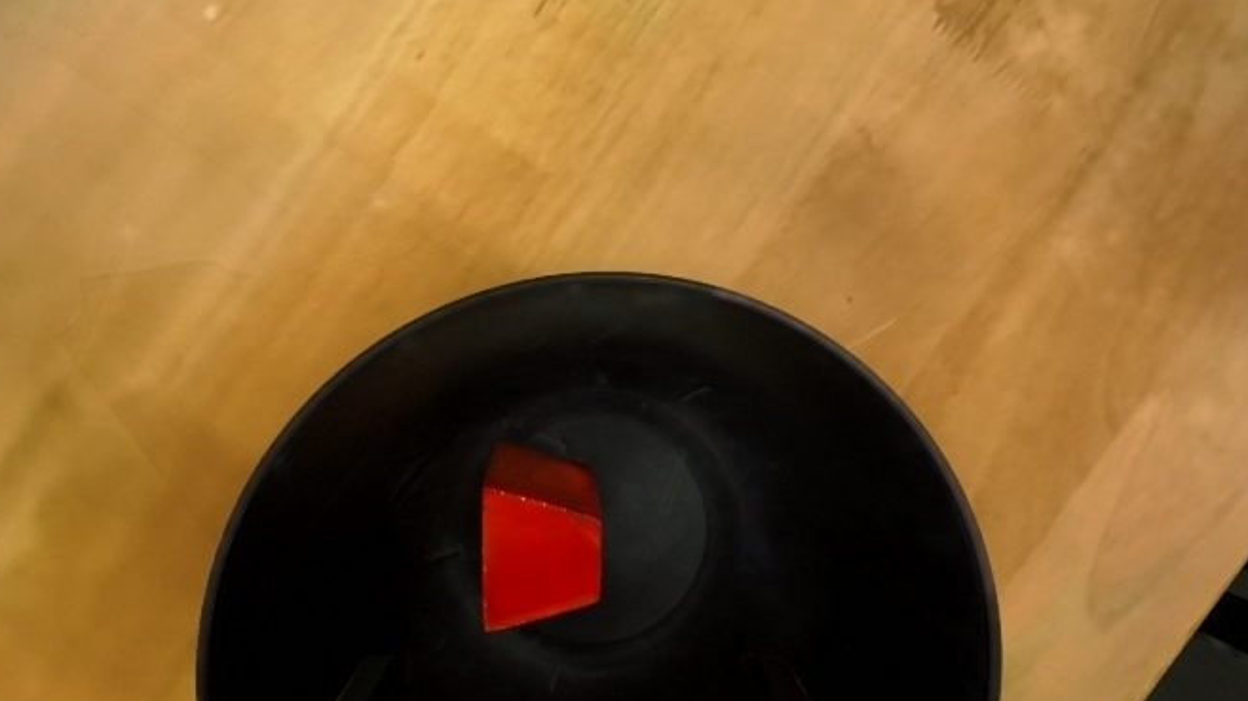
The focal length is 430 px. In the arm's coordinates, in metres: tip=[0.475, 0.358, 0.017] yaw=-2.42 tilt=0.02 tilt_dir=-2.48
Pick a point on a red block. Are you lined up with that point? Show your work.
Red block: at (517, 549)
Going straight down, the gripper lands at: (574, 569)
Gap right in the picture ≈ -0.015 m
Gap up in the picture ≈ 0.005 m
Picture right, in the arm's axes = (cos(yaw), sin(yaw)) = (cos(-2.42), sin(-2.42)) = (-0.751, -0.661)
Picture up, in the arm's axes = (-sin(yaw), cos(yaw)) = (0.661, -0.751)
Move = gap right · picture right + gap up · picture up = -0.015 · (-0.751, -0.661) + 0.005 · (0.661, -0.751) = (0.015, 0.006) m
Target = tip + move = (0.475, 0.358) + (0.015, 0.006) = (0.490, 0.364) m
Distance to move = √(0.015² + 0.006²) = 0.016 m
Lined up (within 0.02 m)? 0.016 < 0.02, so yes
